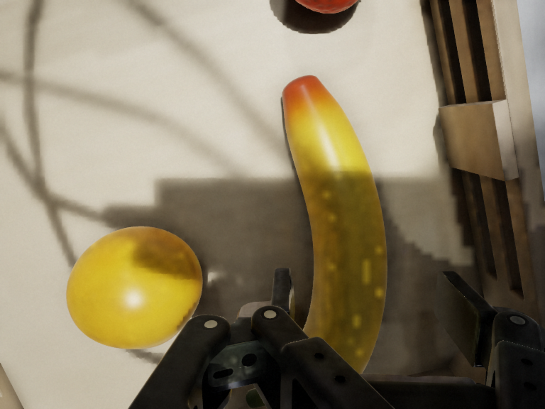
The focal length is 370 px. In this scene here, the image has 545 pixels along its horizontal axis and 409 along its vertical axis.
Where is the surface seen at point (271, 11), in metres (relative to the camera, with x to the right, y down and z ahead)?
(-0.001, -0.092, 0.174)

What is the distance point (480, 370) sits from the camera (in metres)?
0.191

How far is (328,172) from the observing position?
159 mm

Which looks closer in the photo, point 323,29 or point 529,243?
point 529,243

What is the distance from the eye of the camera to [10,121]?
0.614ft

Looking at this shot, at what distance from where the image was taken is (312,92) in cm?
16.1

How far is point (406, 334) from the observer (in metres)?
0.210

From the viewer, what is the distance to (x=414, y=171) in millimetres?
189

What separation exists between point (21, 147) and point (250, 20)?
13.4 cm

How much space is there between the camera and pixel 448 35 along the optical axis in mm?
167

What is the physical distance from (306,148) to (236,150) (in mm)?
43

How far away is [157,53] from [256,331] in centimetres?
14.0

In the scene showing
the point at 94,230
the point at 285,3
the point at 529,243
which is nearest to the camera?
the point at 529,243

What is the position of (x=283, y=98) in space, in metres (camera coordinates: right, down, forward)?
(0.005, -0.049, 0.170)

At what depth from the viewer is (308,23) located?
17.5 centimetres

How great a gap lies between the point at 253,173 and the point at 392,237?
0.082 metres

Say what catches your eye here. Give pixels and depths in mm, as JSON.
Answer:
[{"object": "yellow round fruit", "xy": [154, 287], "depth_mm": 154}, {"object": "yellow banana", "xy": [333, 152], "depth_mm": 158}]

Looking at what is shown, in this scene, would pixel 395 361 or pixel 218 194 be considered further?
pixel 395 361
